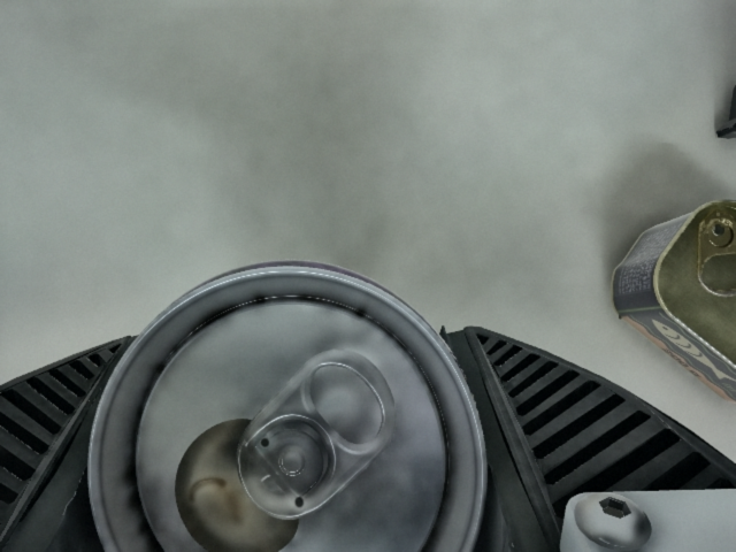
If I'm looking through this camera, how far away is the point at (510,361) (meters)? 0.114 m
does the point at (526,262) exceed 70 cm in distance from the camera No
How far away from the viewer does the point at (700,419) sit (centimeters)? 28.3 cm
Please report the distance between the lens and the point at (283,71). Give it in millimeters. 283 mm
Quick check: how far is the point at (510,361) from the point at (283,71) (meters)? 0.214 m
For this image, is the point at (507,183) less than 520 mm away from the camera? Yes
